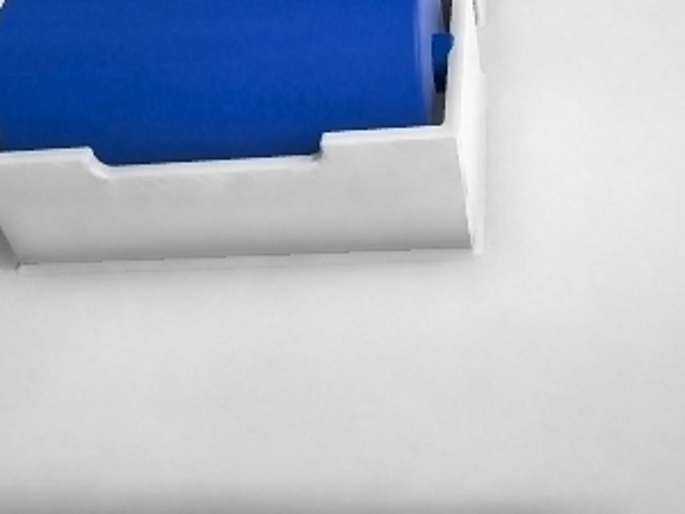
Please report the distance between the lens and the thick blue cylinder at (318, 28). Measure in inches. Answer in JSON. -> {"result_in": 5.2}
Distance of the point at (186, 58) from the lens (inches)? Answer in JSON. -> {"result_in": 5.3}
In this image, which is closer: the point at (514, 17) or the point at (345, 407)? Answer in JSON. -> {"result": "point at (345, 407)"}
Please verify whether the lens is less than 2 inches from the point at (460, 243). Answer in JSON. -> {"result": false}
